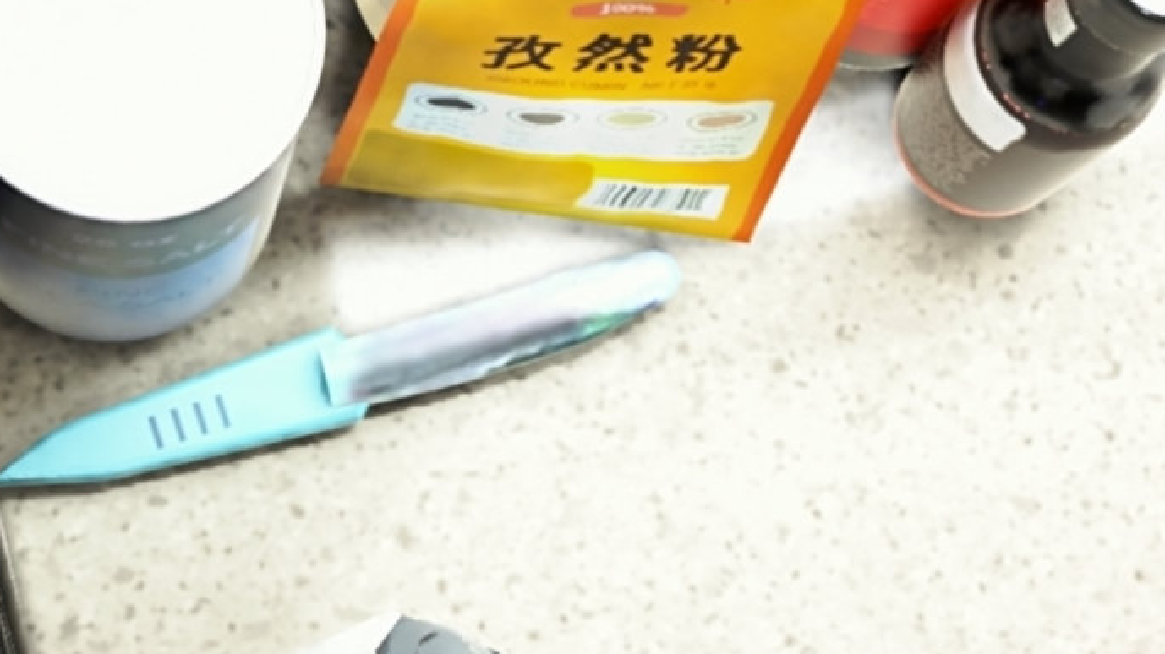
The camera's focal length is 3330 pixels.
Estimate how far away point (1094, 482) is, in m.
0.88
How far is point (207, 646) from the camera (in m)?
0.85
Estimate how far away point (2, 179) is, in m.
0.75
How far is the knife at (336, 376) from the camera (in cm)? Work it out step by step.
Physical span: about 17.3 cm
Opposite edges: (23, 452), (669, 296)
Apparent span = sqrt((669 - 23)^2 + (452 - 296)^2) = 665 px
Distance from the camera = focal length * physical span / apparent span = 3330 * 17.3 / 665 = 86.6 cm
